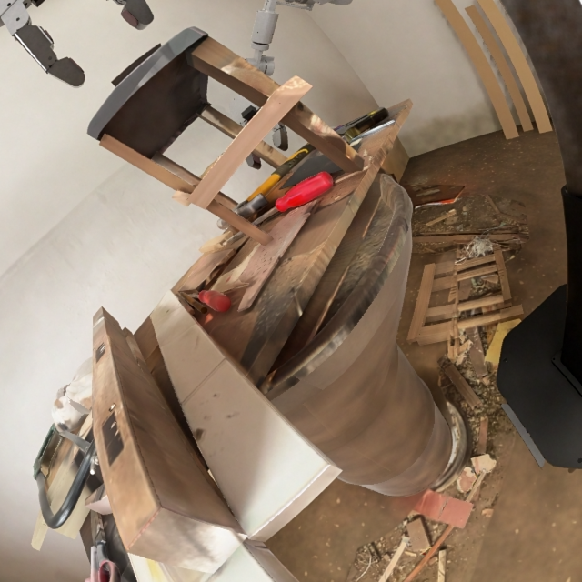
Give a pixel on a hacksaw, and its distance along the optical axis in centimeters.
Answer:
(39,471), 27.3 centimeters

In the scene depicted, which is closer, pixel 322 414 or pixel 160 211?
pixel 322 414

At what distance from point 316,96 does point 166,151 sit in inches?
51.80

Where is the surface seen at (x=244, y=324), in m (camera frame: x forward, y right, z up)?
(0.269, -0.044, -0.031)

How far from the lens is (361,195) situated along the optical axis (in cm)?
33.3

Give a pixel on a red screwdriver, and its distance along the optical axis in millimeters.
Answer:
[304,195], 389 millimeters

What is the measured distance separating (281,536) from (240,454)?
1.19 m

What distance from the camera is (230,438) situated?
0.15 m

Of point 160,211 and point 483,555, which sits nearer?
point 483,555

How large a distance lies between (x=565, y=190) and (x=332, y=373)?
45.1 cm

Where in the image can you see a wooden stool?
(146, 123)

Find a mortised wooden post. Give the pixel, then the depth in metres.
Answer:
(192,513), 0.089 metres

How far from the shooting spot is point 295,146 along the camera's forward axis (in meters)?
1.61

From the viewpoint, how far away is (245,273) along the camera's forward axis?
1.136 feet

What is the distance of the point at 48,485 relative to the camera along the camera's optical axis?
10.23 inches

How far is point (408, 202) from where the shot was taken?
292 millimetres

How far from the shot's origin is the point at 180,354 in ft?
0.89

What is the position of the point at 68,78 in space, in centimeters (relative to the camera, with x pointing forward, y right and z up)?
(20.5, -26.8, 25.6)

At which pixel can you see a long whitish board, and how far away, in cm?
(225, 416), 16.9 cm

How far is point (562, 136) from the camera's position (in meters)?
0.22

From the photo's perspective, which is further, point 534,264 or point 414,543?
point 534,264

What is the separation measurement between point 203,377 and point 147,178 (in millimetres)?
1121
